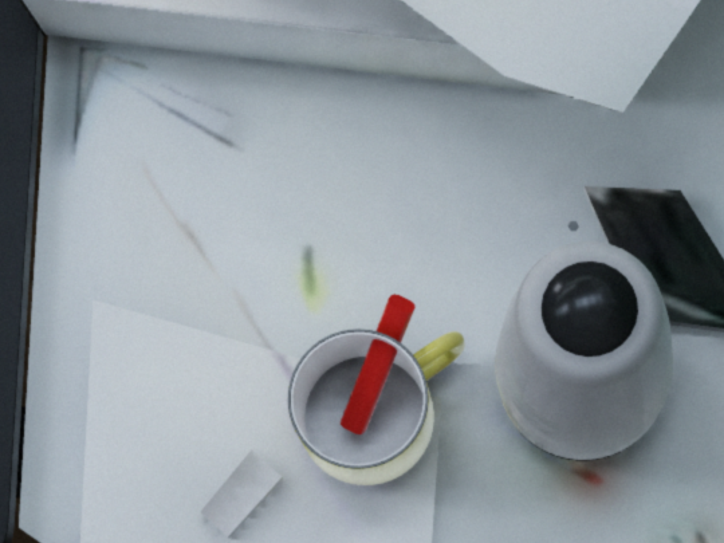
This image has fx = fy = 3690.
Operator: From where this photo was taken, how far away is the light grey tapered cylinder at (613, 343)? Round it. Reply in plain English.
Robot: From the look of it, the light grey tapered cylinder at (613, 343) is 2.0m from the camera.
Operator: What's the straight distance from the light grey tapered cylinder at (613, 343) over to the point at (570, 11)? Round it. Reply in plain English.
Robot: Going straight from the light grey tapered cylinder at (613, 343) to the point at (570, 11) covers 0.2m.
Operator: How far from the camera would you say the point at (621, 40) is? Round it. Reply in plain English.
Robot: The distance from the camera to the point at (621, 40) is 2.0m.
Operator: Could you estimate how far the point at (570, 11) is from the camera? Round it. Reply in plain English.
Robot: The camera is separated from the point at (570, 11) by 2.0m.
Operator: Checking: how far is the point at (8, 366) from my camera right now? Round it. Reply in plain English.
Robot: The point at (8, 366) is at a depth of 2.2m.
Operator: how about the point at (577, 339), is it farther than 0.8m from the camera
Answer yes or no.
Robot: yes
